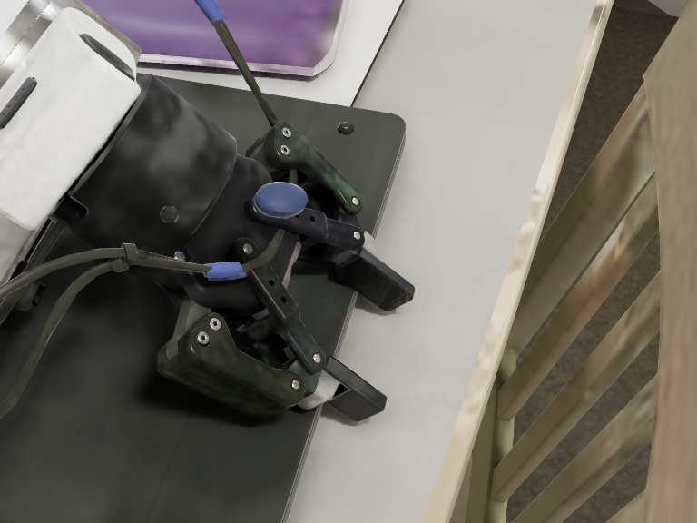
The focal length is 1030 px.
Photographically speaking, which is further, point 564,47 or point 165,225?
point 564,47

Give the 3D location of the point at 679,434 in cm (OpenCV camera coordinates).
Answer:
(13.4, 7.0, 41.4)

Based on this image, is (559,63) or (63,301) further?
(559,63)

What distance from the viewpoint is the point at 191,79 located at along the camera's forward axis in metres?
0.648

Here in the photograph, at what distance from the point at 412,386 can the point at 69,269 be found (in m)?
0.185

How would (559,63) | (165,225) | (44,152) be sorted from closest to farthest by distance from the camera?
1. (44,152)
2. (165,225)
3. (559,63)

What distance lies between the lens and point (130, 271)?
0.438 meters

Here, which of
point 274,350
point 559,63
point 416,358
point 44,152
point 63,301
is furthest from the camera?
point 559,63

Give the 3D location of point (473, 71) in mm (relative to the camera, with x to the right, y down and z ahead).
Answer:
(80, -122, 660)

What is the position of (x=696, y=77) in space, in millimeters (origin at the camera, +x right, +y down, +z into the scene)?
(179, -95, 527)

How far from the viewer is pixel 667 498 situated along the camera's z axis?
0.400m

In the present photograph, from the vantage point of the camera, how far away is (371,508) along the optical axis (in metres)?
0.462

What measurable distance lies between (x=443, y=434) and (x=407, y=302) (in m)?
0.080

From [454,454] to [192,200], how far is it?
173mm

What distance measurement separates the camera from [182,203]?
41.3 centimetres

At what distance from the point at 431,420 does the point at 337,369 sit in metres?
0.062

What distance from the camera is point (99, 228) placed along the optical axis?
0.416 metres

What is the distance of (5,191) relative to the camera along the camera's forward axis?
1.132ft

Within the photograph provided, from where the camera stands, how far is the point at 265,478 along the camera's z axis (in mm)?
448

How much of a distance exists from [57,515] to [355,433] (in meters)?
0.139

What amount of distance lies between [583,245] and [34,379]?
0.359 m

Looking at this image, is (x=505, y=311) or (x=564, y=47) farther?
(x=564, y=47)

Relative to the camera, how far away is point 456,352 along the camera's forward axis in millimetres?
517
